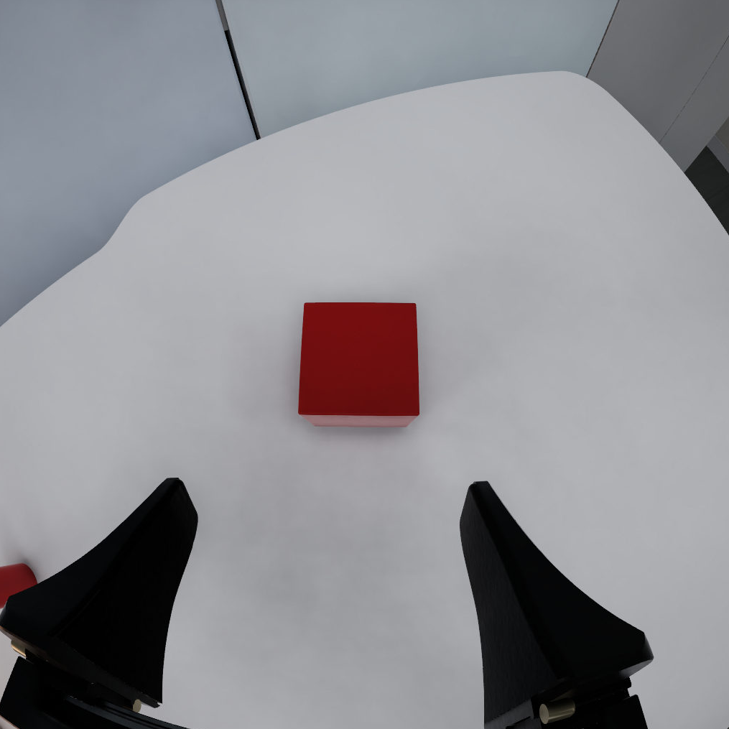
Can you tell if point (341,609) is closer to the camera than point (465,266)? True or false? true
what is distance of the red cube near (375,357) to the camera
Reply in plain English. Approximately 151 millimetres.
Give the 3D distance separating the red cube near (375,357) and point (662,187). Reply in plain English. Estimated: 317 millimetres.
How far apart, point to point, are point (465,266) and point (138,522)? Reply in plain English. That's roughly 204 millimetres.
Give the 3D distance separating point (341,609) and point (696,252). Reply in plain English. Best guess: 367 millimetres.
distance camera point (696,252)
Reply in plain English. Roughly 224 millimetres from the viewpoint.
